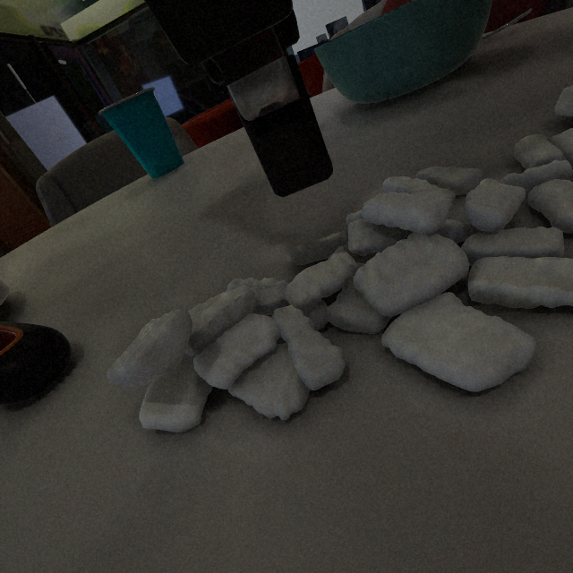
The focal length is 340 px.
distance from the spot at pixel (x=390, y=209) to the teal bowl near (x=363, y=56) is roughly 26.8 cm
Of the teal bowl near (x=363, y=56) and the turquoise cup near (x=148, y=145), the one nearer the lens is the teal bowl.
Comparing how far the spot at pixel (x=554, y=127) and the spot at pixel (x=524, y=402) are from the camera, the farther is the spot at pixel (x=554, y=127).
